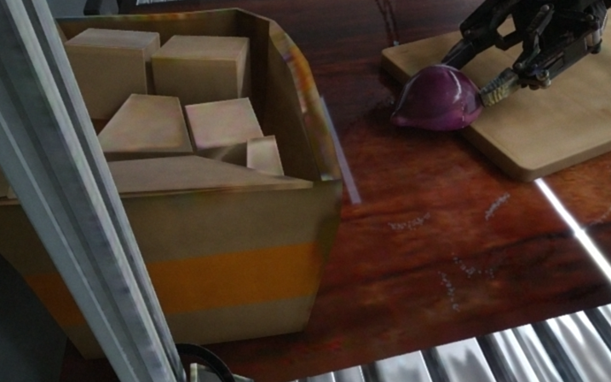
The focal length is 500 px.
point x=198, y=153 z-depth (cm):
29.4
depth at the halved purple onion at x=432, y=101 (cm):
45.6
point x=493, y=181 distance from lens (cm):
43.9
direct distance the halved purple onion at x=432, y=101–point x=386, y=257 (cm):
16.3
